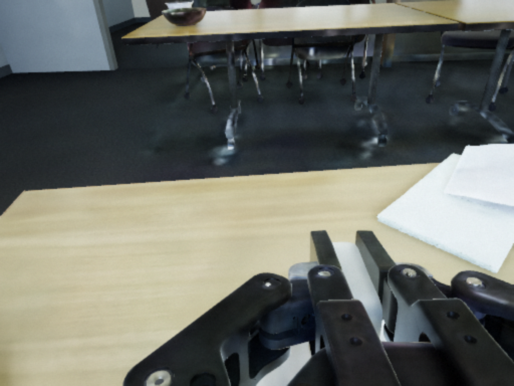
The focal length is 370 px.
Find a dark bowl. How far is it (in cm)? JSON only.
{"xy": [184, 15], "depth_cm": 158.8}
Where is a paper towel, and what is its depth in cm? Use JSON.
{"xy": [449, 214], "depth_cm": 38.3}
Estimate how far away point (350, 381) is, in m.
0.073
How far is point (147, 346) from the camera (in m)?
0.274
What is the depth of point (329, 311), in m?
0.095
